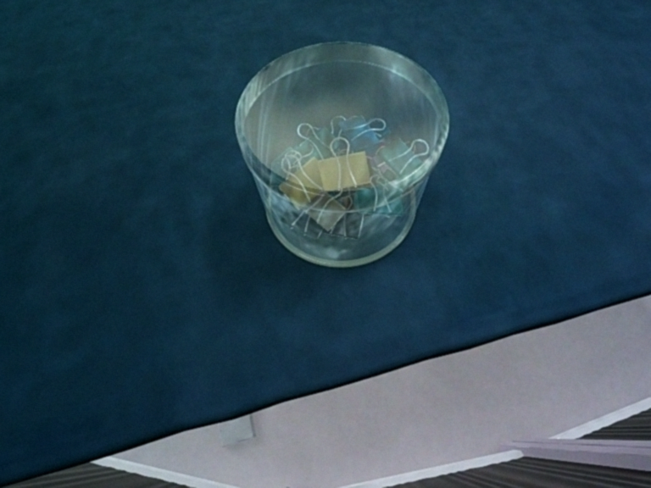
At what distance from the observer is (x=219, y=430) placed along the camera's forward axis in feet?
2.594

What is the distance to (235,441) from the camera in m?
0.779

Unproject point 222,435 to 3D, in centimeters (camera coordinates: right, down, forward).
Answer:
(-21.7, 40.5, 78.4)

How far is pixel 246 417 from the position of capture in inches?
31.46

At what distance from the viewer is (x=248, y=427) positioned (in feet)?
2.592

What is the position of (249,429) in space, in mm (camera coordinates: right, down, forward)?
(-161, 394, 788)

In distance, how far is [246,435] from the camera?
30.85 inches

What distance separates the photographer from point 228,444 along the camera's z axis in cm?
77.7

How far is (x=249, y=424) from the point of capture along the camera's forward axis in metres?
0.792

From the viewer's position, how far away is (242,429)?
789 mm
